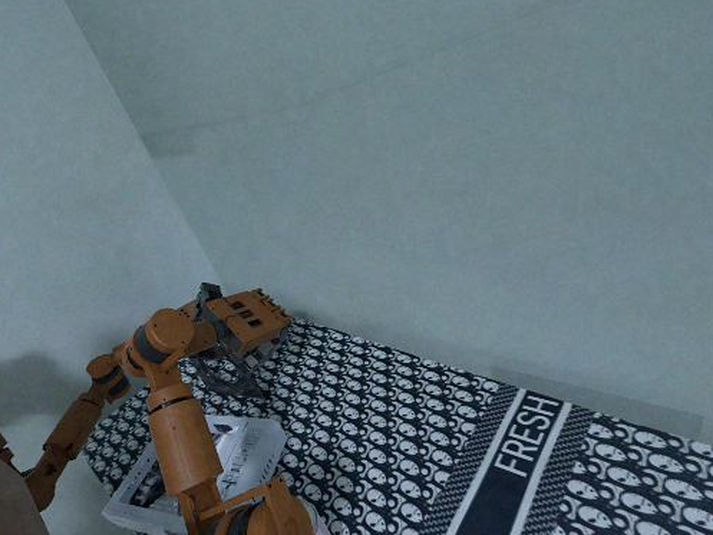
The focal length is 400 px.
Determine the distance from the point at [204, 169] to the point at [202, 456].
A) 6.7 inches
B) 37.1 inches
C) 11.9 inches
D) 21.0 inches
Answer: B)
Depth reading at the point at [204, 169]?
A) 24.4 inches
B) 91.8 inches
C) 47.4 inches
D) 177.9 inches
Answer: C)
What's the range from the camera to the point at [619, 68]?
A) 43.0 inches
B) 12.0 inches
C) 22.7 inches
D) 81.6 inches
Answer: C)
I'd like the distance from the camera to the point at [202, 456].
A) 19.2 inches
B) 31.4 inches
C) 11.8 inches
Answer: A)
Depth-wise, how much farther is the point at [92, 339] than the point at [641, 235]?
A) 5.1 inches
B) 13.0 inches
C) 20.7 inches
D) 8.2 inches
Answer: C)
